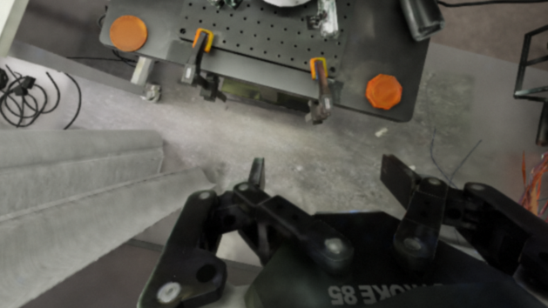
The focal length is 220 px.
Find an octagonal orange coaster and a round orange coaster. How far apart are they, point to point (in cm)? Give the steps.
Octagonal orange coaster: at (383, 91), depth ≈ 40.2 cm
Round orange coaster: at (136, 34), depth ≈ 39.5 cm
Gap across the image ≈ 46.7 cm
Depth gap = 40.2 - 39.5 = 0.7 cm
Straight-line distance = √(gap across the image² + depth gap²) = √(46.7² + 0.7²) = 46.7 cm
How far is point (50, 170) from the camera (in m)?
0.605
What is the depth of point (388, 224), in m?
0.089
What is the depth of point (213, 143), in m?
1.239
